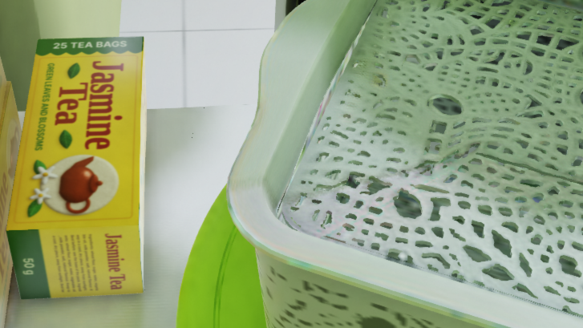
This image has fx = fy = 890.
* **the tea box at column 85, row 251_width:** 2.5 inches
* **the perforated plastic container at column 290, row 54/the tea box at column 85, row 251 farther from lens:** the tea box
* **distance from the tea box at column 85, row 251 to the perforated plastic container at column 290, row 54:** 6.5 inches
